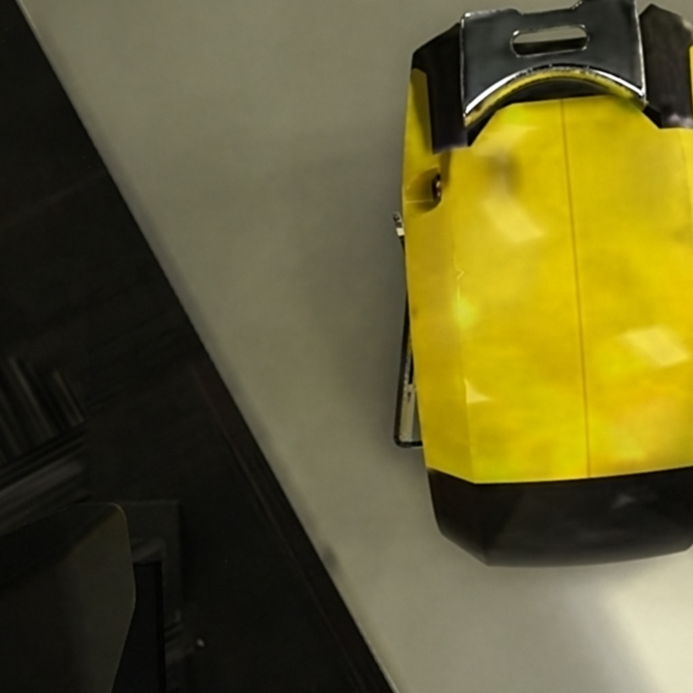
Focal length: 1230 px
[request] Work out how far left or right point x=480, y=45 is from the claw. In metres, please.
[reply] Left: 0.012 metres
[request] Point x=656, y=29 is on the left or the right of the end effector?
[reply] Right
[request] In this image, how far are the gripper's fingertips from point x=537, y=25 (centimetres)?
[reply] Roughly 7.7 centimetres
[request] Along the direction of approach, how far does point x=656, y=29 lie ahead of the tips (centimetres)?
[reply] Roughly 6.8 centimetres
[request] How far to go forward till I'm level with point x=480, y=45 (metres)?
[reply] Roughly 0.065 metres
